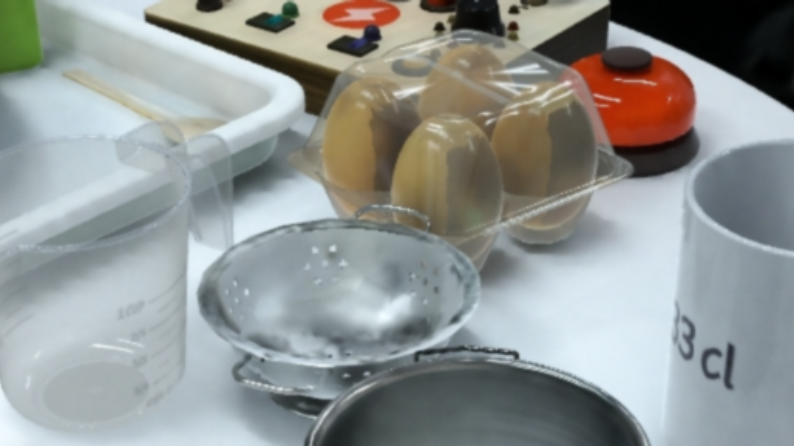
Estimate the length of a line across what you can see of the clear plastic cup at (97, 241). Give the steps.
Real size ≈ 10.8 cm
Endpoints: (80, 134), (127, 425)
Apparent size = √((127 − 80)² + (425 − 134)²) = 295 px
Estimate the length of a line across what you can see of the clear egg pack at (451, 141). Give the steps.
Real size ≈ 11.5 cm
Endpoints: (332, 86), (588, 204)
Apparent size = √((588 − 332)² + (204 − 86)²) = 282 px
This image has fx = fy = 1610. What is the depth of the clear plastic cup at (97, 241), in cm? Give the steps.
Distance = focal length × real size / apparent size = 1610 × 10.8 / 295 = 58.9 cm
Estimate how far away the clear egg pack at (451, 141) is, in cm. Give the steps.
Distance = focal length × real size / apparent size = 1610 × 11.5 / 282 = 65.7 cm
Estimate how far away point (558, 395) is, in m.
0.48
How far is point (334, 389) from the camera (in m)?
0.55
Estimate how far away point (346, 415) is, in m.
0.47
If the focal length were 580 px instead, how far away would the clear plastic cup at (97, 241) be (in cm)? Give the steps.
Distance = focal length × real size / apparent size = 580 × 10.8 / 295 = 21.2 cm
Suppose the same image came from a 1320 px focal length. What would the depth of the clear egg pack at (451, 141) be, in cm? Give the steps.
Distance = focal length × real size / apparent size = 1320 × 11.5 / 282 = 53.8 cm
